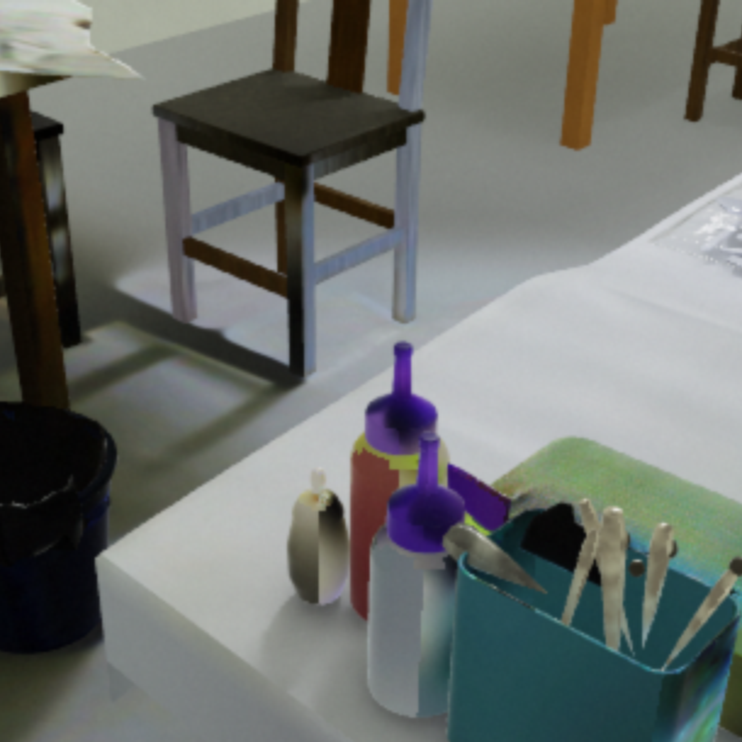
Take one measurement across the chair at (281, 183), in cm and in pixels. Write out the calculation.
Actual span ≈ 48.0 cm
Edge pixels: (163, 177), (417, 191)
Span in the image = √((417 - 163)² + (191 - 177)²) = 254 px
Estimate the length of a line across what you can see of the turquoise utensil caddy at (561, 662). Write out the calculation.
Actual span ≈ 14.5 cm
Edge pixels: (452, 635), (722, 704)
Span in the image = √((722 - 452)² + (704 - 635)²) = 279 px
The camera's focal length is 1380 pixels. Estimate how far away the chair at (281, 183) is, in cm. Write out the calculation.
Depth = focal length × actual span / span in the image = 1380 × 48.0 / 254 = 260.8 cm
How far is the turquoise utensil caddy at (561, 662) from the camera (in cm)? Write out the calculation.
Depth = focal length × actual span / span in the image = 1380 × 14.5 / 279 = 71.7 cm
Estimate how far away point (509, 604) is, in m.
0.706
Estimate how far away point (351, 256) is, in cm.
258.3
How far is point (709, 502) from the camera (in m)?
0.867
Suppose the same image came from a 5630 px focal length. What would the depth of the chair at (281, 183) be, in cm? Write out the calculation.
Depth = focal length × actual span / span in the image = 5630 × 48.0 / 254 = 1063.9 cm
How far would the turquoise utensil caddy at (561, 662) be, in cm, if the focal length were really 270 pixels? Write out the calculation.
Depth = focal length × actual span / span in the image = 270 × 14.5 / 279 = 14.0 cm
